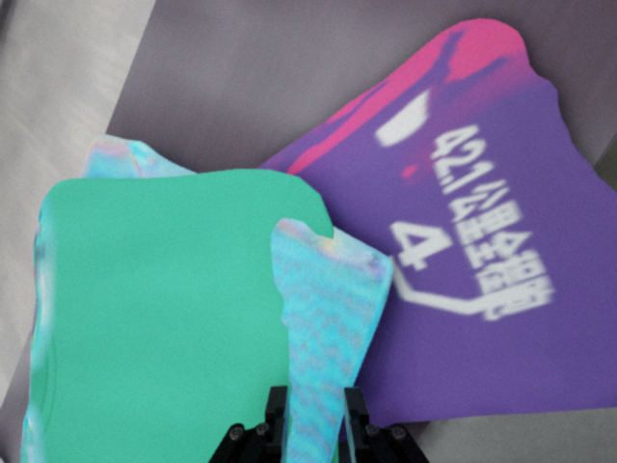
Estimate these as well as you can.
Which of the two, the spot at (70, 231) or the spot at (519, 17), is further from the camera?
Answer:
spot at (70, 231)
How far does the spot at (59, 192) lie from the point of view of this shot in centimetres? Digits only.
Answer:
30.5
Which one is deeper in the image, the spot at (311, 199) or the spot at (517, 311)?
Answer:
spot at (311, 199)
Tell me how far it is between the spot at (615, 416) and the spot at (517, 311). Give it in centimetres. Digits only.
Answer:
41.3
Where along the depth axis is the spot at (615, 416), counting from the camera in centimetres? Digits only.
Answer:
37.6
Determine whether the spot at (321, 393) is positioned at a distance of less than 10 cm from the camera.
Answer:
no
